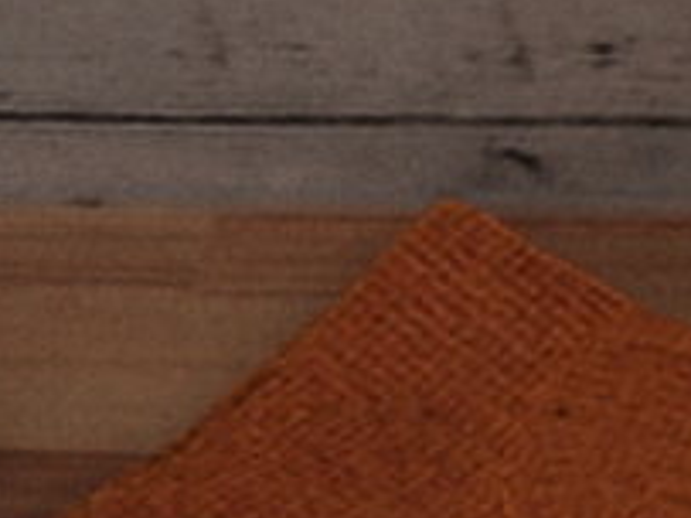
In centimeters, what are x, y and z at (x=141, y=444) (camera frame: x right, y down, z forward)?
(-2.4, 2.1, 56.8)

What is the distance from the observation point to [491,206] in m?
0.601

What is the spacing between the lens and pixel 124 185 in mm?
614

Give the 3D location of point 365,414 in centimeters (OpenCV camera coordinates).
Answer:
(0.2, 1.7, 55.6)

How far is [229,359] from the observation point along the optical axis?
1.905 feet

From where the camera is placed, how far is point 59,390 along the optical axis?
0.579 m

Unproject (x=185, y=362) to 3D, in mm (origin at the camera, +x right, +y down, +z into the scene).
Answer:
(-19, 12, 581)

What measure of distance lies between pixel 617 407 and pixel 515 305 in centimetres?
2.4

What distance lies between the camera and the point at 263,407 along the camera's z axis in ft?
1.836

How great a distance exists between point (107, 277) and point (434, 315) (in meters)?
0.047

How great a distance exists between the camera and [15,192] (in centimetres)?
61.5

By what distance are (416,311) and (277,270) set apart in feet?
0.094

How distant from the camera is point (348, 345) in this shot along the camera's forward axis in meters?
0.568

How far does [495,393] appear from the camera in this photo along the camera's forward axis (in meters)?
0.557

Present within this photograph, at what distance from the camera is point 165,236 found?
603mm

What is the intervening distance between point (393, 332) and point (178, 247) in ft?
0.139
